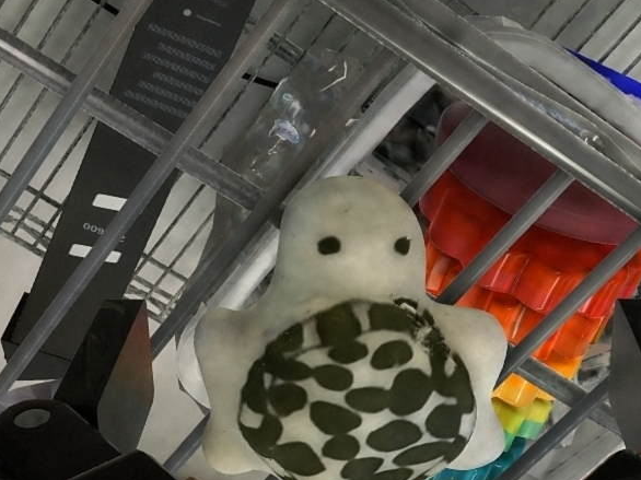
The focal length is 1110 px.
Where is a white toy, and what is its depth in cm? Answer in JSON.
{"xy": [351, 304], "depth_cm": 19.5}
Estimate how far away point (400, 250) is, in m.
0.196
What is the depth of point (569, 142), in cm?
19.7
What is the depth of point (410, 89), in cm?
68.9
